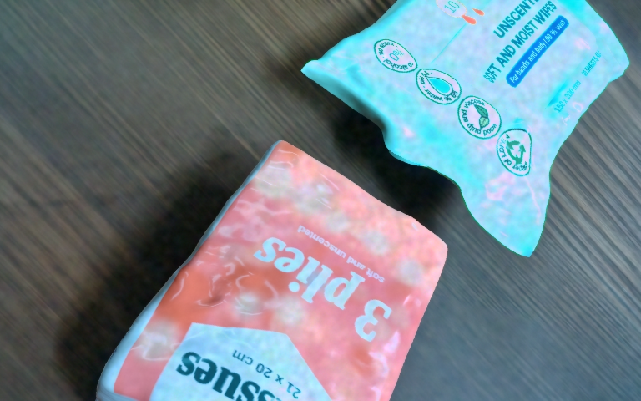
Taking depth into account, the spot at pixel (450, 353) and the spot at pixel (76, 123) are 4.7 inches apart.
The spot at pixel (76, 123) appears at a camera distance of 6.4 inches.
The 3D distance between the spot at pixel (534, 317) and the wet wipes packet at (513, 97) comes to 2.8 inches.
